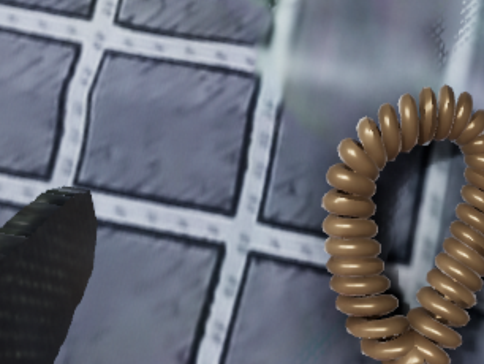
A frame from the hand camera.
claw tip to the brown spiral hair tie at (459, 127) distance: 6 cm
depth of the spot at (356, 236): 14 cm
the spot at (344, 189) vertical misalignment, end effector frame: 2 cm down
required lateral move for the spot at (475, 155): right
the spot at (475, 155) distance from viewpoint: 14 cm
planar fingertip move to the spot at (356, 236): 1 cm to the right; 3 cm down
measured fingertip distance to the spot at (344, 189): 5 cm
